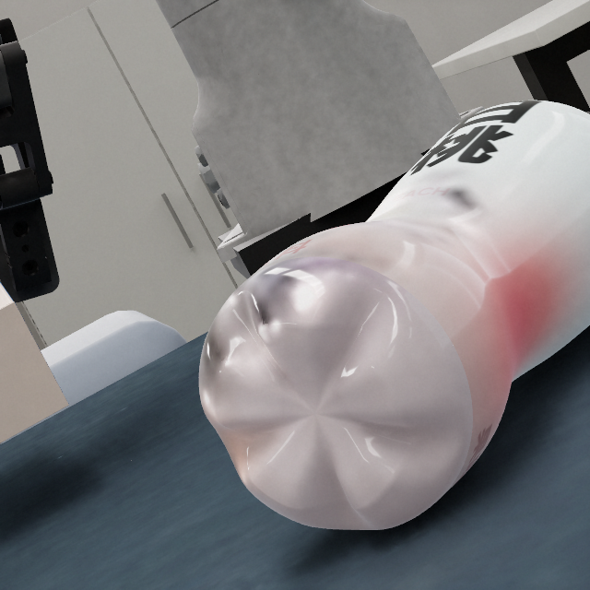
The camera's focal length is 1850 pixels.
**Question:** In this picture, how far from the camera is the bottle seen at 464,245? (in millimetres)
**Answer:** ~436 millimetres.

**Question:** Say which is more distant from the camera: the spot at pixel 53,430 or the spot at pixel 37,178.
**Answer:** The spot at pixel 53,430.

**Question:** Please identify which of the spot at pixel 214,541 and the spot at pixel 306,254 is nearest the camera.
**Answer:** The spot at pixel 306,254.

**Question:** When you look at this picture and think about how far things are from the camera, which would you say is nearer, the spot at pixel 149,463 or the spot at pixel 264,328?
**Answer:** The spot at pixel 264,328.

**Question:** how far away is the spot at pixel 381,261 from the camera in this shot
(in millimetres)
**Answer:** ~408 millimetres.

